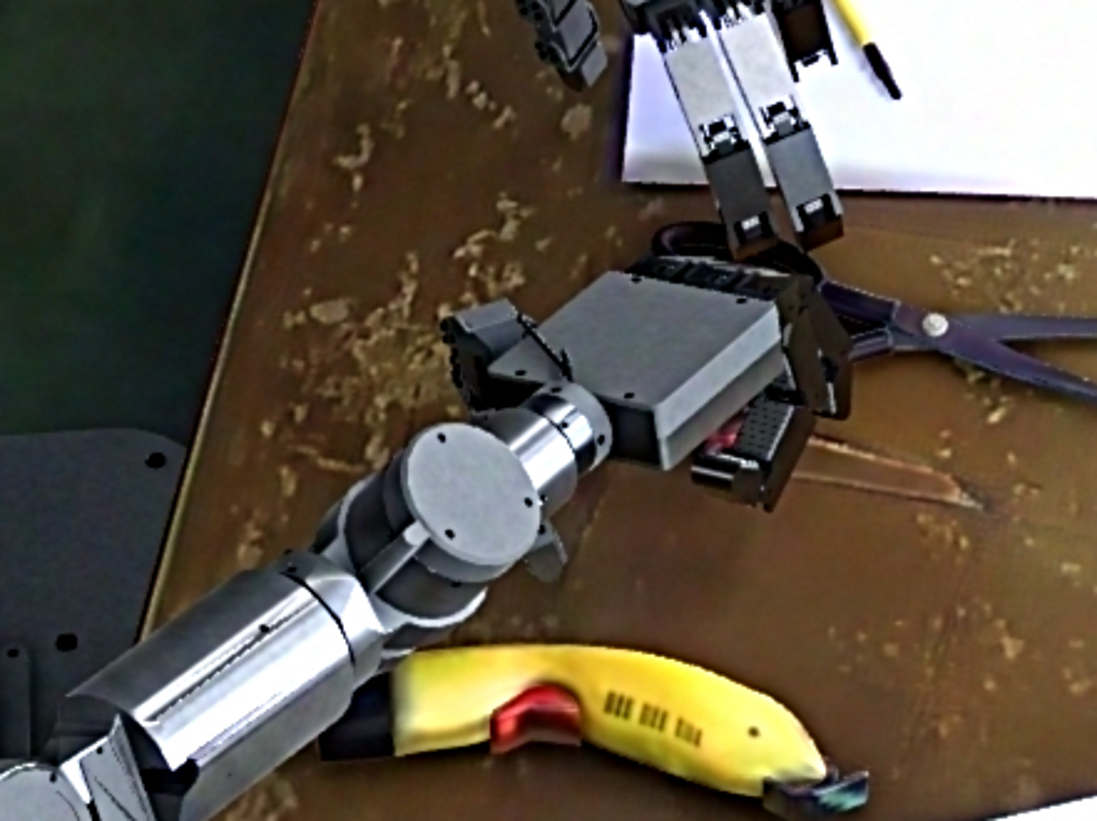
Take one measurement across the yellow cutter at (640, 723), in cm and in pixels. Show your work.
Actual size ~ 19.8 cm
Edge pixels: (388, 682), (817, 753)
Size in pixels = sqrt((817 - 388)**2 + (753 - 682)**2) = 435 px
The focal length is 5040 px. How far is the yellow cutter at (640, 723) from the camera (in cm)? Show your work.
Depth = focal length * actual size / size in pixels = 5040 * 19.8 / 435 = 229.4 cm
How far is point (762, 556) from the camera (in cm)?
239.9
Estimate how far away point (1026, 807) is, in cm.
229.0
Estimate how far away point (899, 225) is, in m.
2.55
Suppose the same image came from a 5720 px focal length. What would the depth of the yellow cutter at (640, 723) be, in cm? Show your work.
Depth = focal length * actual size / size in pixels = 5720 * 19.8 / 435 = 260.4 cm
